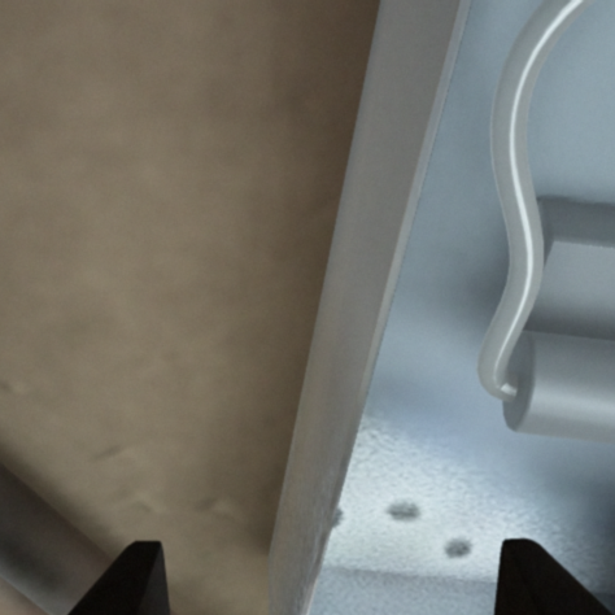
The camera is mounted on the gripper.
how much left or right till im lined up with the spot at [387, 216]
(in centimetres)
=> 1.0 cm right
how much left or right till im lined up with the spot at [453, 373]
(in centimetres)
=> 3.2 cm right
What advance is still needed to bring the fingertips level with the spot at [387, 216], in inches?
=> 2.9 in
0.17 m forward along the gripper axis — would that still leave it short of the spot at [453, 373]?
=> no
